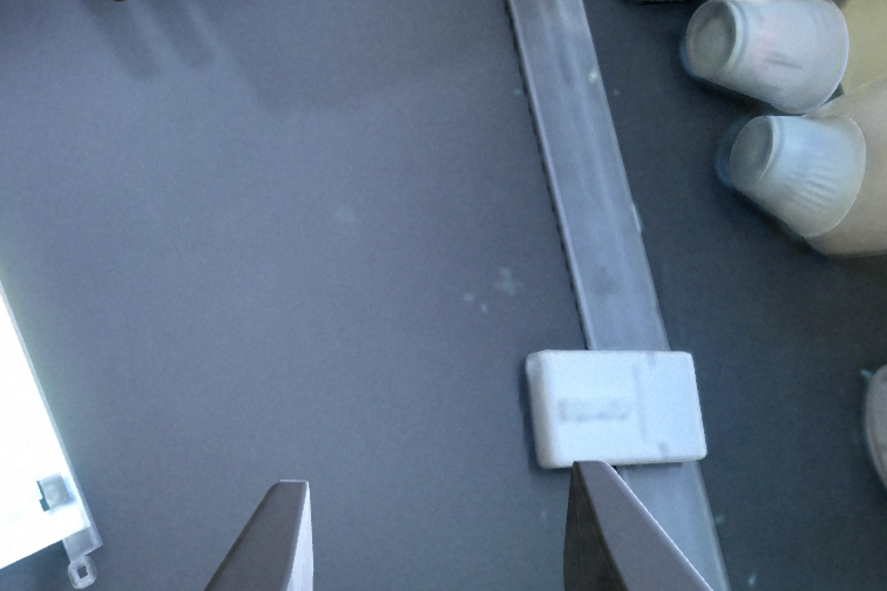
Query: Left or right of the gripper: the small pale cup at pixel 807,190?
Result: right
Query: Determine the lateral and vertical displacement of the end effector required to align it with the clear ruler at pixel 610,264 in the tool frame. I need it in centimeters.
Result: right: 6.9 centimeters / down: 16.8 centimeters
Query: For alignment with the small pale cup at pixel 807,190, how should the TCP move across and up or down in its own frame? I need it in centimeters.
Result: right: 15.3 centimeters / down: 17.2 centimeters
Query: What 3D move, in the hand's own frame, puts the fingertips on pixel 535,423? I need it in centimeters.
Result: right: 3.8 centimeters / down: 18.3 centimeters / forward: 21.3 centimeters
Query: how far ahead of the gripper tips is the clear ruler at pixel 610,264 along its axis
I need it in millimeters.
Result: about 278 millimeters
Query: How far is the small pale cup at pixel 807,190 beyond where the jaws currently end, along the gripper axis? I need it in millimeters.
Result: about 333 millimeters
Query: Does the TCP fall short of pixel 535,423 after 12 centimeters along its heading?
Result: yes
